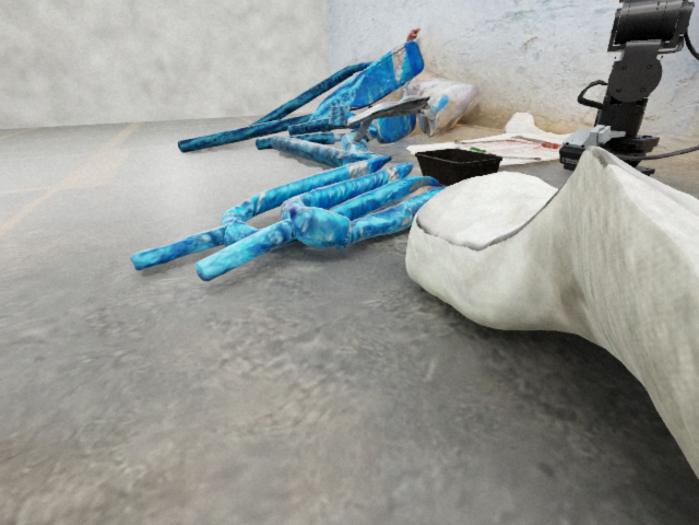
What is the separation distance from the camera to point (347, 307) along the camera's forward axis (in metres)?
0.41

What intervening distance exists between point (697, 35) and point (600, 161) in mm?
1177

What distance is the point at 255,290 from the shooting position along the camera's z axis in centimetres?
45.6

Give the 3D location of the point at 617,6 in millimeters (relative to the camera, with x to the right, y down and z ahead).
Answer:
(783, -748, 1105)

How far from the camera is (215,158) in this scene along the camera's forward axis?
134.3 cm

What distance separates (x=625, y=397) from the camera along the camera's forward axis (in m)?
0.29

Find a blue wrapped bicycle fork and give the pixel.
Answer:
(295, 216)

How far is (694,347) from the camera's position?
0.437 feet

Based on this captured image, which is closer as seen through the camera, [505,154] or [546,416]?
[546,416]

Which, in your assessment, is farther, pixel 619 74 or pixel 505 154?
pixel 505 154

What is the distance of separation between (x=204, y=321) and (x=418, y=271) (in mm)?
234

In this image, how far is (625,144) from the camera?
0.57 m

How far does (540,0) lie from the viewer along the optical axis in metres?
1.32

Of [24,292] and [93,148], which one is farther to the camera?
[93,148]

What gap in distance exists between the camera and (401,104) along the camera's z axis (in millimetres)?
981

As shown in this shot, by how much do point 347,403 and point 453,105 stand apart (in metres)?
1.60

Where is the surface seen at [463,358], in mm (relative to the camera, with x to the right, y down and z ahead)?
(100, 84, 333)

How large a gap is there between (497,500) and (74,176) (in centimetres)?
133.8

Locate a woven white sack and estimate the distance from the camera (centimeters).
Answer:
[607,288], 19.4 centimeters
